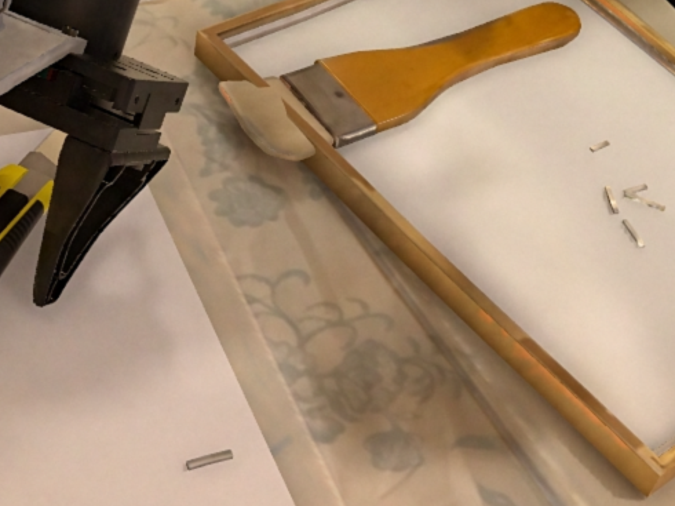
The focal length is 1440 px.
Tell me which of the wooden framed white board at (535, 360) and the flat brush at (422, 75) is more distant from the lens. the flat brush
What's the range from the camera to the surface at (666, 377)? 59.9 centimetres
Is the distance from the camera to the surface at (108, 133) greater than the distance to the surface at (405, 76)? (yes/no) no
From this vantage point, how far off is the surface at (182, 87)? 57.3 centimetres
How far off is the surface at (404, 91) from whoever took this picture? 68.6 centimetres
